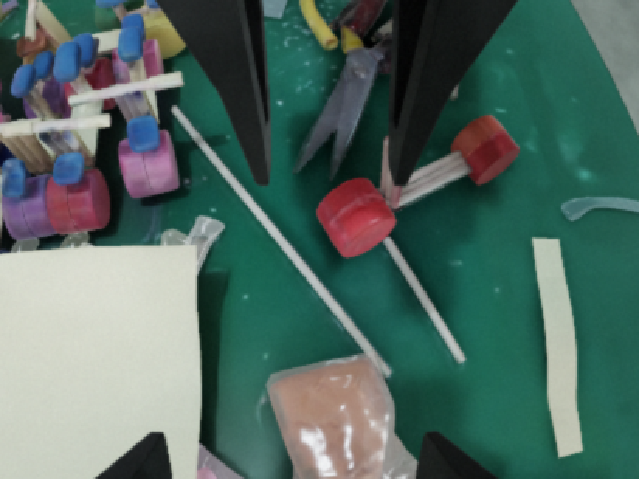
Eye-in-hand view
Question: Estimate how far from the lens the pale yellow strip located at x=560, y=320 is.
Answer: 24.4cm

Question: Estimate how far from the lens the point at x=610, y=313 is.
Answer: 25.3cm

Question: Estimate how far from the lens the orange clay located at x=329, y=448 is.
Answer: 19.9cm

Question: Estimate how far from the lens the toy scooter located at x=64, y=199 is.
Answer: 23.4cm

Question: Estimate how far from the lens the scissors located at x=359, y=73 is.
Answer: 29.6cm

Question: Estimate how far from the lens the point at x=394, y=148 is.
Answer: 13.7cm

